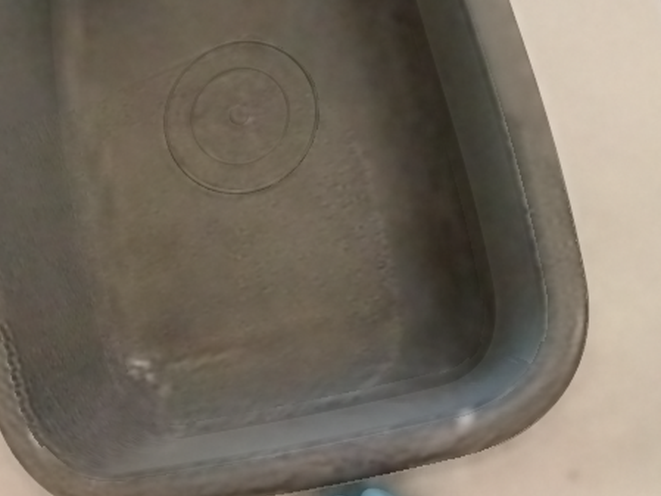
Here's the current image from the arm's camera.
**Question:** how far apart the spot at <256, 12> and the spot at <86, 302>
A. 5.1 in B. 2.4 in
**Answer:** A. 5.1 in

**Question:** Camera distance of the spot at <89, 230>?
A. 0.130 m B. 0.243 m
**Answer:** B. 0.243 m

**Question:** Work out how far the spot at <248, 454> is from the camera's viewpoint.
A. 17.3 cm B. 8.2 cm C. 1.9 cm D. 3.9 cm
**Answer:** A. 17.3 cm

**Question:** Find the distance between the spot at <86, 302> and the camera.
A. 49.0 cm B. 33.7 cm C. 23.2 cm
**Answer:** C. 23.2 cm

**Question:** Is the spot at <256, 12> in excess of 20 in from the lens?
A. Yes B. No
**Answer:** B. No

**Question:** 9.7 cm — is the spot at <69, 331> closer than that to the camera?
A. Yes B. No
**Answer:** B. No

